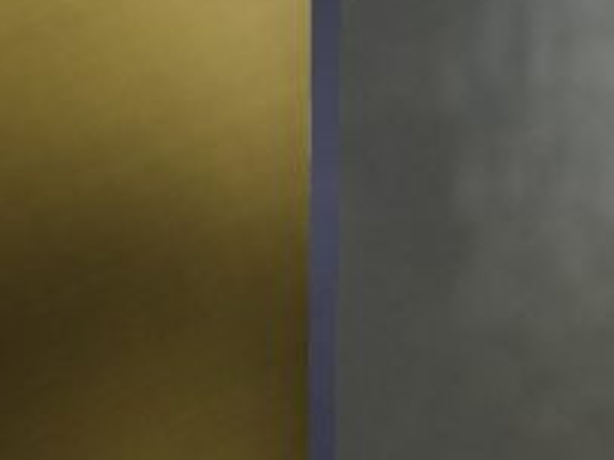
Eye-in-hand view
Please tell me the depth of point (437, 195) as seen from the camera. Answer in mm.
260 millimeters
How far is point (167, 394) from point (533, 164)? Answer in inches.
3.7 inches
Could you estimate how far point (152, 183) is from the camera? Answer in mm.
300 millimeters
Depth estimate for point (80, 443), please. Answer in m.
0.319 meters
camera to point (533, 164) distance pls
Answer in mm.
259 millimeters
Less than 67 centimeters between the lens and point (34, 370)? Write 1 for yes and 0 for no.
1
